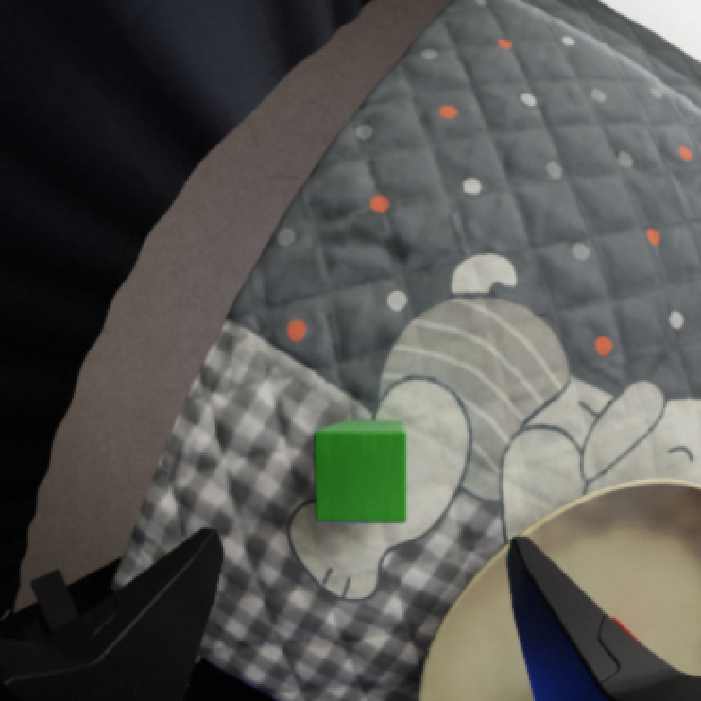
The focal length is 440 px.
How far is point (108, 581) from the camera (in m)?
0.70
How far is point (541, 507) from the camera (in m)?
0.19
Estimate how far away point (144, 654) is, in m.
0.07
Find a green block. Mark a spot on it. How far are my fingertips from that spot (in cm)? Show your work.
Where the fingertips would meet: at (360, 552), depth ~ 10.7 cm
Green block: at (365, 461), depth ~ 12.7 cm
Forward = object depth - fingertip depth = 12.7 - 10.7 = 2.0 cm
Right of the fingertips ~ 0.0 cm
Down from the fingertips ~ -2.1 cm
Total distance = sqrt(forward**2 + right**2 + down**2) = sqrt(2.0**2 + 0.0**2 + (-2.1)**2) = 2.9 cm
